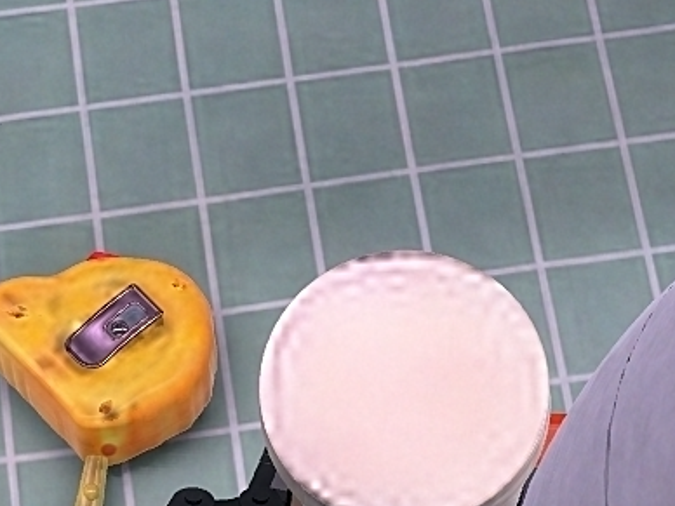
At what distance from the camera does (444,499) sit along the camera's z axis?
0.855 m

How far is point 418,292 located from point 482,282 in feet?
0.057

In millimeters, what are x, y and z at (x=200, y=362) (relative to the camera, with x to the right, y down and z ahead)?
(-46, 37, 1103)

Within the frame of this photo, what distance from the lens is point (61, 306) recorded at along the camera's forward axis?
3.651 ft

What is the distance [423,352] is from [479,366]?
15 millimetres

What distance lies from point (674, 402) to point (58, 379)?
0.671 metres

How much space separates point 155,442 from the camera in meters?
1.111

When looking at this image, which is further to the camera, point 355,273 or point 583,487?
point 355,273

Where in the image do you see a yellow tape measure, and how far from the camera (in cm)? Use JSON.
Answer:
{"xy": [72, 362], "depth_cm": 110.2}

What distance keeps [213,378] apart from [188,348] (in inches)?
0.86

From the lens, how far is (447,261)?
0.878m

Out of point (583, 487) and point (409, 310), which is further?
point (409, 310)

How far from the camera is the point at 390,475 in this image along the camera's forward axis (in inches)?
33.77

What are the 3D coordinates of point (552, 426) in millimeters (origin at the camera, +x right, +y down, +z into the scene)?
(70, 57, 1071)

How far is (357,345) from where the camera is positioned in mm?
871

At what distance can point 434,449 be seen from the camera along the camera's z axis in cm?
86.0

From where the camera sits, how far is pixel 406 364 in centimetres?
86.8
